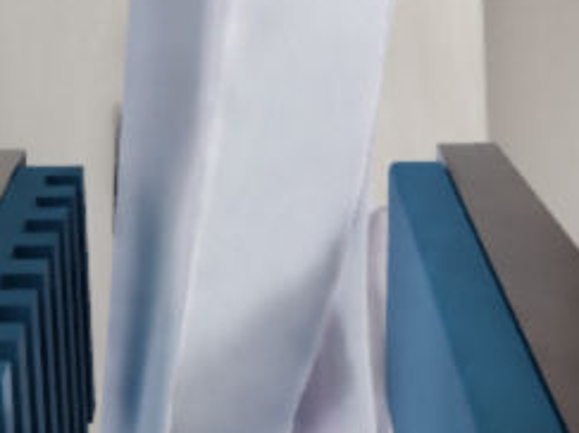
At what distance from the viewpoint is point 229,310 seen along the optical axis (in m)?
0.063

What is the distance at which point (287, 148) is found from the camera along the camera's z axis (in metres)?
0.064

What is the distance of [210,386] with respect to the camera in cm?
6.3

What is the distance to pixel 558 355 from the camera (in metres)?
0.059

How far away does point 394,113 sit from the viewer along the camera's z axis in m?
0.763

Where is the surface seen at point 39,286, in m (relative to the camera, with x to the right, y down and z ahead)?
(-0.012, 0.003, 0.069)

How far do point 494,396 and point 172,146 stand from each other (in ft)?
0.084

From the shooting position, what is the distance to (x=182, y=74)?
7.3cm

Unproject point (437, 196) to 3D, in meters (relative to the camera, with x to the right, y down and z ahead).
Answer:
(0.008, -0.001, 0.080)

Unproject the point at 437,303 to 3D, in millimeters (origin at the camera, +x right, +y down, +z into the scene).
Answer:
(7, 4, 66)

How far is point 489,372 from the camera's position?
0.058 meters

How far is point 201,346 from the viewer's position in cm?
6.1

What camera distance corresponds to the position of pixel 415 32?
0.835 metres
